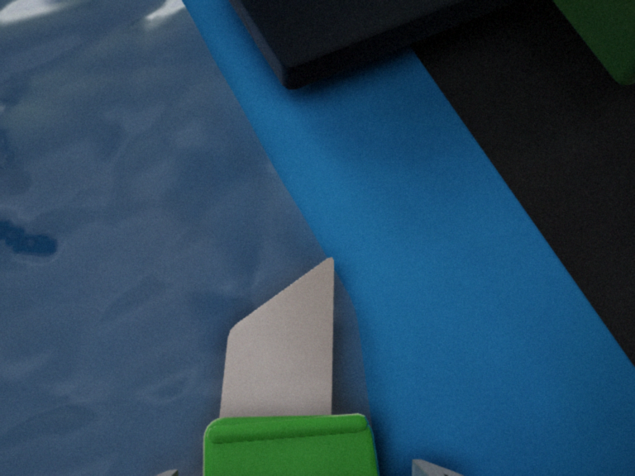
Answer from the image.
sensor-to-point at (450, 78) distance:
15 centimetres
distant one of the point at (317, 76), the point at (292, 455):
The point at (317, 76)
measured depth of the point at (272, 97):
14 centimetres
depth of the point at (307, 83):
14 centimetres
